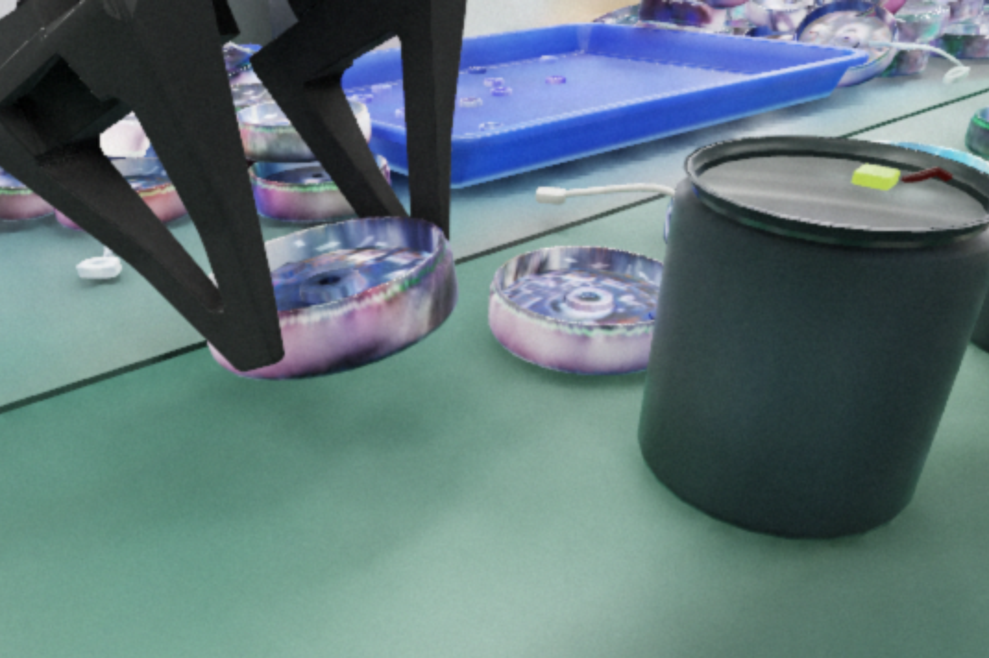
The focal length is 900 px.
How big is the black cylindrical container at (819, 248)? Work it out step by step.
Real span ≈ 9.8 cm
Opposite edges: (776, 537), (856, 138)
Apparent span = sqrt((856 - 776)^2 + (537 - 138)^2) = 407 px
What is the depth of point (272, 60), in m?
0.25
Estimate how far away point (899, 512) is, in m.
0.21
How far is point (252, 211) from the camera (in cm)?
17.8
